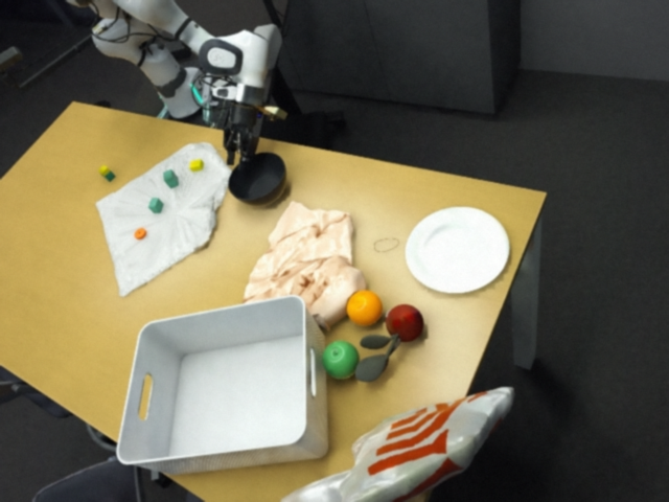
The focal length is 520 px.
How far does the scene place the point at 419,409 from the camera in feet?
3.35

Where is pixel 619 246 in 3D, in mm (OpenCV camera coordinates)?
(1174, -19, 2146)

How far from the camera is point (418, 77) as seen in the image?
270.0 cm

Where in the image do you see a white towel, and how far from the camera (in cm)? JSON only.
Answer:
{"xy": [136, 265], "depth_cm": 146.5}

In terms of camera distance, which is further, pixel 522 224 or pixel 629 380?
pixel 629 380

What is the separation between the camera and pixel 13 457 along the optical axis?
96.70 inches

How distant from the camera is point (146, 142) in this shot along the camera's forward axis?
1775 mm

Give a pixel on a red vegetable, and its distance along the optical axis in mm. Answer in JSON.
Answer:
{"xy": [398, 318], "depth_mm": 1057}

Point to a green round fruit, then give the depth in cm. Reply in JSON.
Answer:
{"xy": [342, 363], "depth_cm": 104.5}

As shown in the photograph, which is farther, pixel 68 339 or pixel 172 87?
pixel 172 87

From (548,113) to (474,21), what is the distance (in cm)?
67.3

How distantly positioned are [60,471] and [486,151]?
2.51 m

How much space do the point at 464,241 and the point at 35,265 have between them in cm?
128.4

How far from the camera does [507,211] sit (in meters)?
1.21

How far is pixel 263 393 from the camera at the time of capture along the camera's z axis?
1.13 metres

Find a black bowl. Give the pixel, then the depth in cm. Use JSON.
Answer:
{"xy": [252, 189], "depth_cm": 149.1}

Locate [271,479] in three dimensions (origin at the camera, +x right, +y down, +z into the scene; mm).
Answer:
(-125, 453, 1032)

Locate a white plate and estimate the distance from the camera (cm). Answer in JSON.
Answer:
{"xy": [457, 245], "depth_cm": 119.6}

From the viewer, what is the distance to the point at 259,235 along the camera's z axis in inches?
54.84

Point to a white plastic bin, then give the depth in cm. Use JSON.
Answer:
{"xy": [271, 390], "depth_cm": 113.3}

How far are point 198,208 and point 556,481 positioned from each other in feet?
4.85

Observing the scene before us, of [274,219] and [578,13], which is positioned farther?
[578,13]

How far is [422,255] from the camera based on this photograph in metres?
1.20
